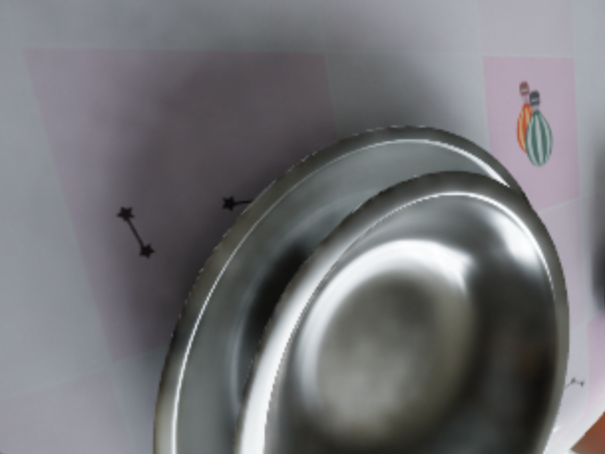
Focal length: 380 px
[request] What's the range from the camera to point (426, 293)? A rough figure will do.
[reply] About 18 cm from the camera.
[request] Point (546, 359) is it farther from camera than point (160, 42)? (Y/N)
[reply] Y
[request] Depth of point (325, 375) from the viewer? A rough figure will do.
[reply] Close to 16 cm.
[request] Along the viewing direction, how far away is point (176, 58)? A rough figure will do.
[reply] About 13 cm from the camera.
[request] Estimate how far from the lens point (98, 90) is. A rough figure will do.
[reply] Around 12 cm.
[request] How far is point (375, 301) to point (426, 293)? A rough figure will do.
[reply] Close to 3 cm.
